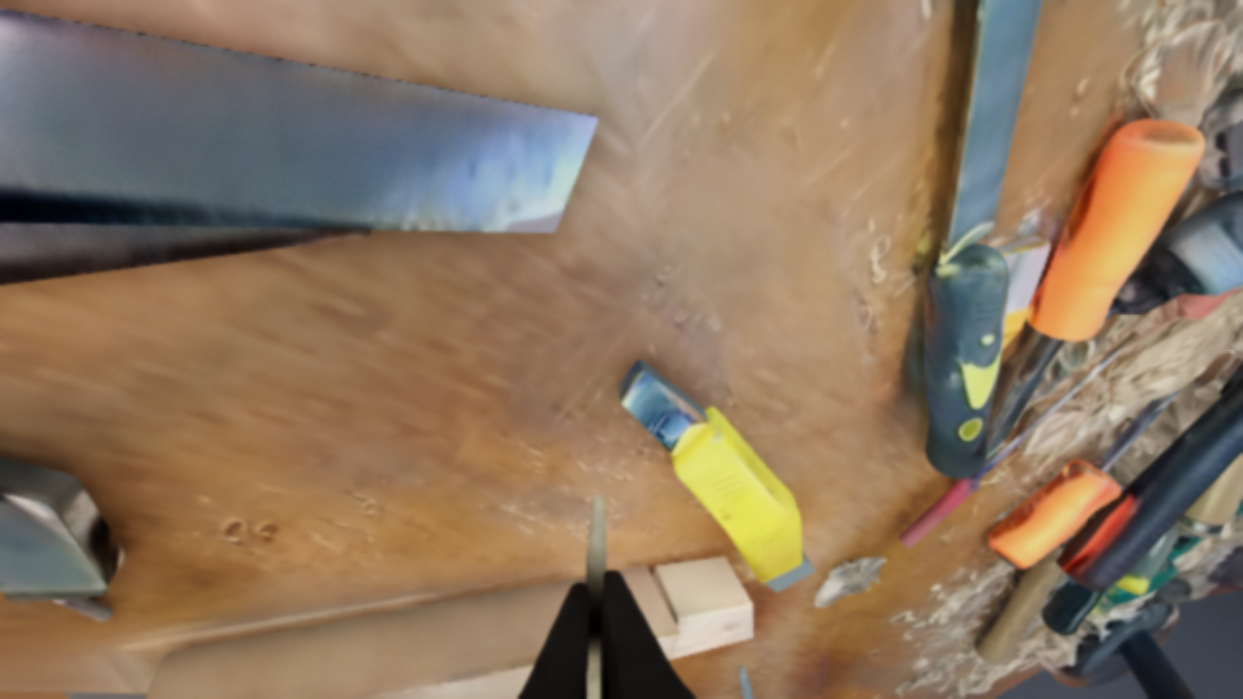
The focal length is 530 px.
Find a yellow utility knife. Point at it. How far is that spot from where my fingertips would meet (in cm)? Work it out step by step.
Where the fingertips would meet: pixel (594, 601), depth: about 10.4 cm
Yellow utility knife: pixel (729, 476), depth: about 21.6 cm
Ahead = object depth - fingertip depth = 21.6 - 10.4 = 11.2 cm
Right of the fingertips: about 4.9 cm
Down from the fingertips: about 0.3 cm
Distance = sqrt(ahead^2 + right^2 + down^2) = sqrt(11.2^2 + 4.9^2 + 0.3^2) = 12.2 cm
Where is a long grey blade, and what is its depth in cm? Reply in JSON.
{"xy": [241, 142], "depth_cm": 11.6}
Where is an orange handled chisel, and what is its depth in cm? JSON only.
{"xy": [1067, 307], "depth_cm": 21.3}
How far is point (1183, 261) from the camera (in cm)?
21.6
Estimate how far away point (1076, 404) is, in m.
0.289
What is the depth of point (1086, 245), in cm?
20.0
